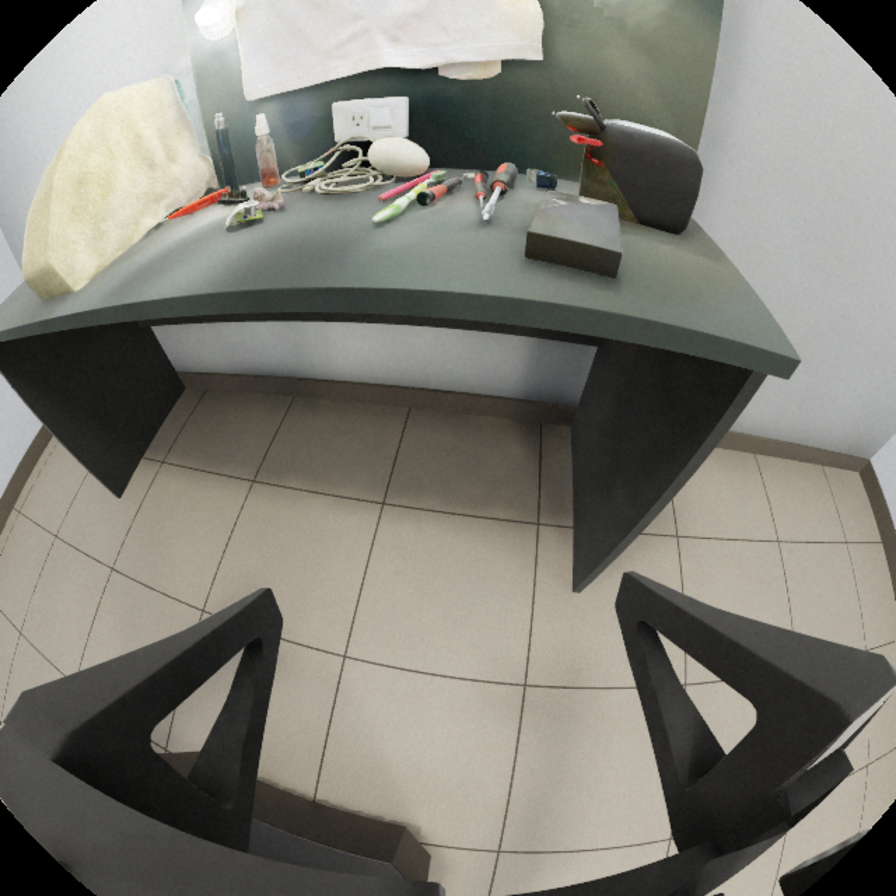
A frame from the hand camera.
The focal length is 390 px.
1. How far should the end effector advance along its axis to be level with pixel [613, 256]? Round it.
approx. 23 cm
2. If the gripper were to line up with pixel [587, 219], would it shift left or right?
right
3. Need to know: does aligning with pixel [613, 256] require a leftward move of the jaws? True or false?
false
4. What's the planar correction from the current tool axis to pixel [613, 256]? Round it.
14 cm to the right, 12 cm up
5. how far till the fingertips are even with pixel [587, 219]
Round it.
approx. 29 cm
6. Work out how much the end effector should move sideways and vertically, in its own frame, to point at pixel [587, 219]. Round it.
14 cm to the right, 16 cm up
